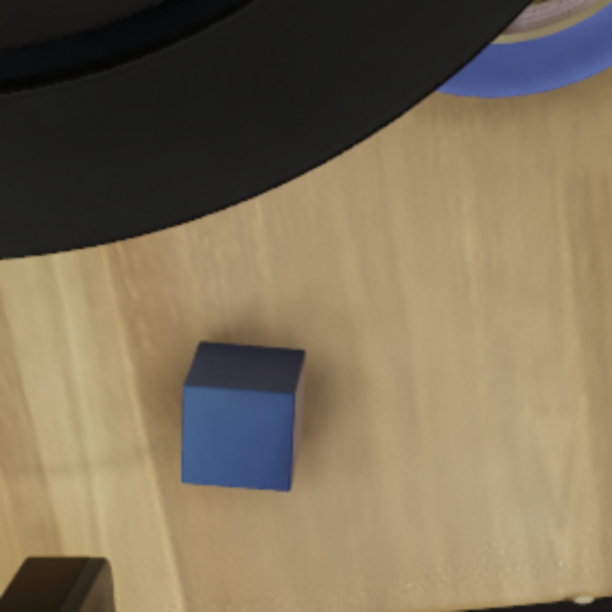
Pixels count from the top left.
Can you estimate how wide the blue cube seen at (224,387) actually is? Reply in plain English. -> The span of the blue cube seen at (224,387) from edge to edge is 28 millimetres.
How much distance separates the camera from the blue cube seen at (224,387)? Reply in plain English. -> The blue cube seen at (224,387) has a depth from the camera of 409 millimetres.
